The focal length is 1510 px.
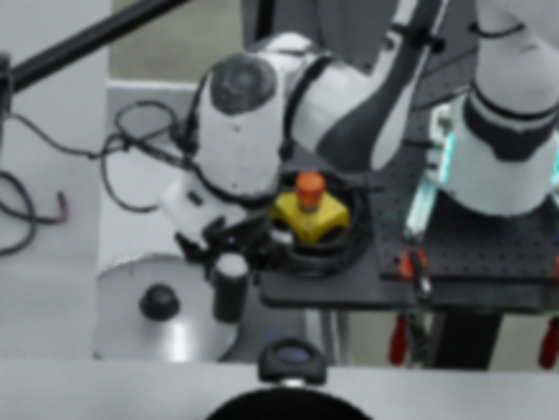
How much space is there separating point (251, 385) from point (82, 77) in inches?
25.14

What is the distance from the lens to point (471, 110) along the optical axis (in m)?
1.97

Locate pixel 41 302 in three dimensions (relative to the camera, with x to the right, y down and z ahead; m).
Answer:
(-0.311, 0.121, 1.958)

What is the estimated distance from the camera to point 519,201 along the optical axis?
2.03 m

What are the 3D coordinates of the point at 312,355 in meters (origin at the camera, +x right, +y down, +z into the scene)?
(0.038, 0.173, 1.802)

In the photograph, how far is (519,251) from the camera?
6.694 ft

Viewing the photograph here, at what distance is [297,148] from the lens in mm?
2170

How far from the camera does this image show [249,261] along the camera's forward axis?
5.617 ft

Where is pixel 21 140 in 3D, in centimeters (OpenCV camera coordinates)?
(-37.6, -10.2, 217.7)

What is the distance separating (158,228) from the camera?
2.35 meters

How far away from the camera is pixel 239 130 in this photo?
1.50 m

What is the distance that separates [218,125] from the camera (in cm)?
150.3

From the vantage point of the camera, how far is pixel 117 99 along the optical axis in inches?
94.99

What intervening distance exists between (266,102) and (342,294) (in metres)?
0.54

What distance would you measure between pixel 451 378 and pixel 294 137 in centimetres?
50.5
